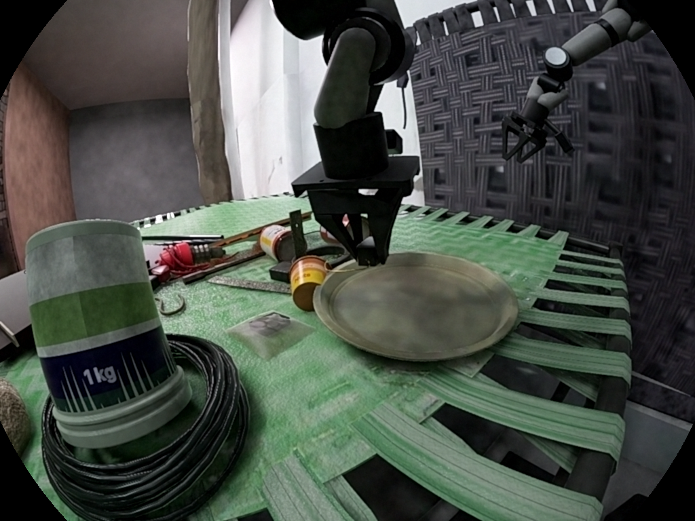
ok so point (110, 239) and the black wire coil at (178, 472), which one is further away from the camera in this shot point (110, 239)
How far does the round tray at (434, 301) lie from the point of view of this shot, in millimetres? 275 millimetres
Range to the small translucent packet at (263, 336), in millimetres? 243 millimetres
Tell me the distance between the camera and point (493, 512). (in millimetres) 63 millimetres
What's the distance from my viewpoint to point (370, 64), in millimetres? 133 millimetres
Which of the two, point (134, 429) or point (292, 273), is further from the camera? point (292, 273)
